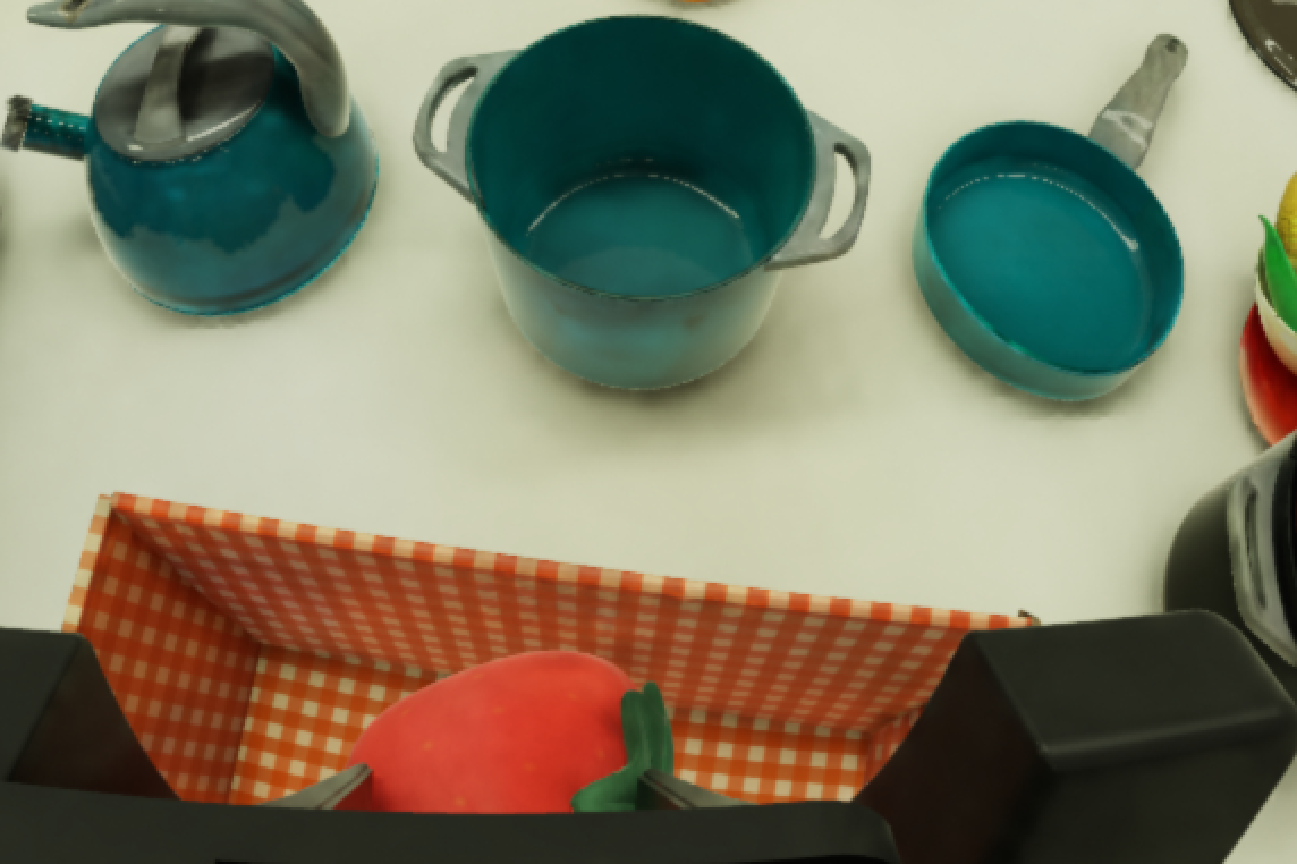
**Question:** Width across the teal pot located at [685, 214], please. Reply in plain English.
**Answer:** The real width of the teal pot located at [685, 214] is roughly 12.1 cm.

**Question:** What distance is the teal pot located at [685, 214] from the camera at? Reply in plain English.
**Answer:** The distance between the lens and the teal pot located at [685, 214] is 40.1 cm.

